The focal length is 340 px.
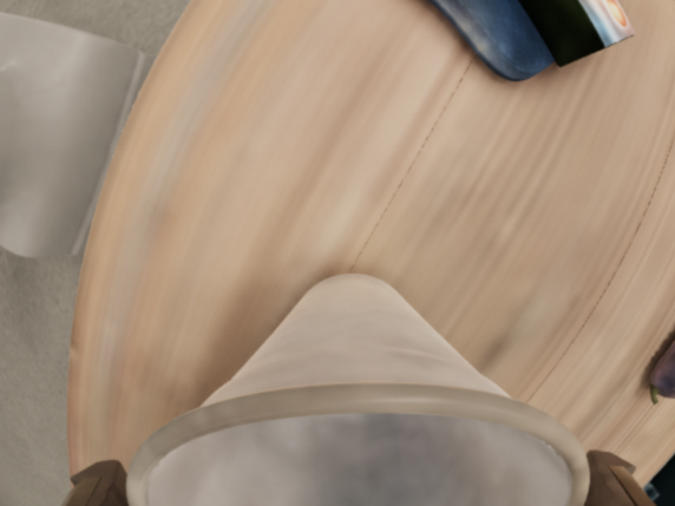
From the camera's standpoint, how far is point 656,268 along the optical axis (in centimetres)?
16.4

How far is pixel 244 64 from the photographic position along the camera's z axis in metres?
0.15

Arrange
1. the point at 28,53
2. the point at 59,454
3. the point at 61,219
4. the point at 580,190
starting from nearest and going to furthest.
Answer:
the point at 580,190, the point at 28,53, the point at 61,219, the point at 59,454

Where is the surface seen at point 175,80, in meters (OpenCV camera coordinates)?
(-0.085, -0.090, 0.150)

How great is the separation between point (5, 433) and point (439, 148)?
1873 millimetres

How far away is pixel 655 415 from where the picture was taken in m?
0.19

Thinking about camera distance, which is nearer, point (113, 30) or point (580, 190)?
point (580, 190)

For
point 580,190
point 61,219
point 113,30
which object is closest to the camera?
point 580,190

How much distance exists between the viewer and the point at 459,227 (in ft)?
0.54

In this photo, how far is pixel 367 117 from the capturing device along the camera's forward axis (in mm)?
153

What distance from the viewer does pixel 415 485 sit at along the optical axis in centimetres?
10.8

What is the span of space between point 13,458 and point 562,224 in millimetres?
2079

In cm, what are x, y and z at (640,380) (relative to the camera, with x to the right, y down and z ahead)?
(24.2, 10.0, 18.4)

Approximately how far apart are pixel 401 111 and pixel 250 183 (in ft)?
0.26

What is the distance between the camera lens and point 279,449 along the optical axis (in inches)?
4.67

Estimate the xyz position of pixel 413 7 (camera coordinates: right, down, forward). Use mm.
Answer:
(37, -123, 138)

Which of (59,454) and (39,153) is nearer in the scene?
(39,153)

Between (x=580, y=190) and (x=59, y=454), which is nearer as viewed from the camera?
(x=580, y=190)

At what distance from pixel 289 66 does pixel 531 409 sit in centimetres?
16.4

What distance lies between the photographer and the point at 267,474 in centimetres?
10.6

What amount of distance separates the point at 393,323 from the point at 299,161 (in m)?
0.10

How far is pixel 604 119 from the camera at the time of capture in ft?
0.48

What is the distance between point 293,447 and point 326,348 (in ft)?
0.28
